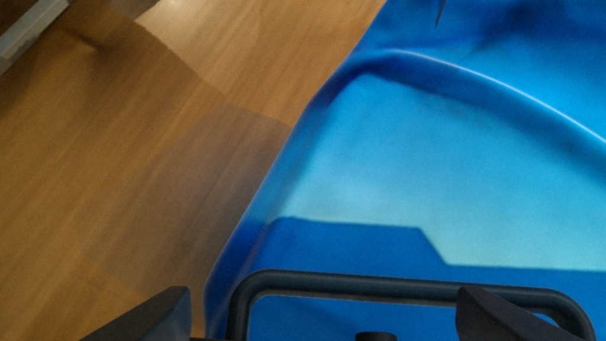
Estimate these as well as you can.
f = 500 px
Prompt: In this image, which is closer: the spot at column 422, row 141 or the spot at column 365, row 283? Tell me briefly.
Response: Closer: the spot at column 365, row 283

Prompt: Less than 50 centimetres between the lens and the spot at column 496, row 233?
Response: yes

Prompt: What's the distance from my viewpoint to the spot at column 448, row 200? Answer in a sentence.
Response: That's 37.5 centimetres.

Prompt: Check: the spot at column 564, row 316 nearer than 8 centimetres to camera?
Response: no

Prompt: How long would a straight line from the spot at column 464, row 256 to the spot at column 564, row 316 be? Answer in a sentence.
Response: The distance is about 17.7 centimetres.

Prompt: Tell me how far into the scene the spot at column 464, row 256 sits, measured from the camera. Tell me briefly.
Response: About 35.4 centimetres.

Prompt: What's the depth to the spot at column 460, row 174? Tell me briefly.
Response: About 38.5 centimetres from the camera.

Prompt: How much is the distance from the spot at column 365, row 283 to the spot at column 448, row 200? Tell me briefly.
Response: roughly 21.4 centimetres

